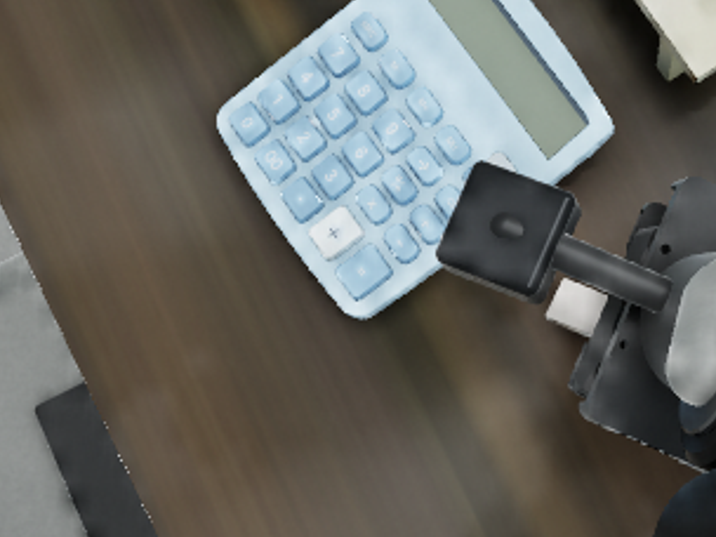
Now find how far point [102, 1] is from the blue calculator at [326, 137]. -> 13.7cm
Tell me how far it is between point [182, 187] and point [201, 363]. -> 8.5cm
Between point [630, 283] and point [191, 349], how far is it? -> 24.0cm
